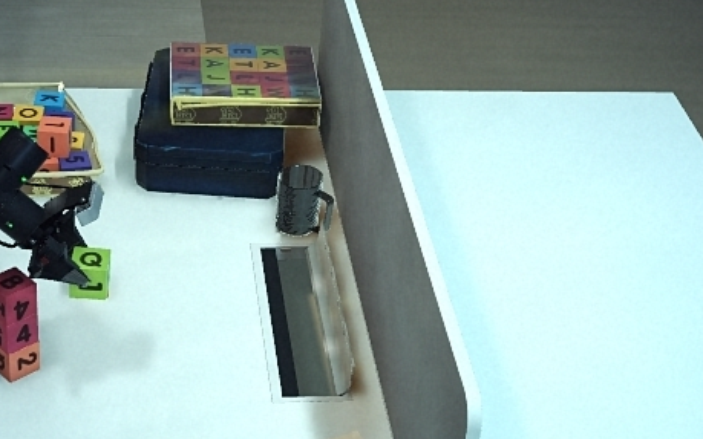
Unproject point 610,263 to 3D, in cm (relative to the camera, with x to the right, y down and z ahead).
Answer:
(42.4, 7.3, 250.3)

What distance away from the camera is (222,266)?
2403 mm

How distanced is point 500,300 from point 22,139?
0.806 meters

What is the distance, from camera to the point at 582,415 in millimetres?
2185

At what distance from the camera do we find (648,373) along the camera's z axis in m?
2.275

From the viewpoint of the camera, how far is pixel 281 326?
2.296 meters

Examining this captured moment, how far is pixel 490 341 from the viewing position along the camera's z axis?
230.6cm

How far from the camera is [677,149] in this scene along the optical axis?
283.0 centimetres

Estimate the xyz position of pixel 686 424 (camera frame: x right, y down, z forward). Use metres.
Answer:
(0.479, 0.293, 2.188)

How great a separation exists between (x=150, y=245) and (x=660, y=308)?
2.665ft

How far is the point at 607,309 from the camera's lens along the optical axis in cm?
239.8

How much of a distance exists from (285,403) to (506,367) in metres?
0.339

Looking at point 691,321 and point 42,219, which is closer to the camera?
point 42,219

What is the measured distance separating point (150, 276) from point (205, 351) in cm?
19.8

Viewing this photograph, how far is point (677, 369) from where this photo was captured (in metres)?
2.290

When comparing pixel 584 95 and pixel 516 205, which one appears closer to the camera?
pixel 516 205

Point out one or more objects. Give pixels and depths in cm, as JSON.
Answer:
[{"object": "dark grey mug", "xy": [288, 217], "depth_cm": 246.8}, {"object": "orange block", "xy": [58, 138], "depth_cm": 250.8}, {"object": "red letter block", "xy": [6, 291], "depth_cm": 206.1}, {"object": "green letter block", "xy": [98, 269], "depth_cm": 205.0}, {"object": "dark blue box", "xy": [255, 159], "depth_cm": 252.2}]
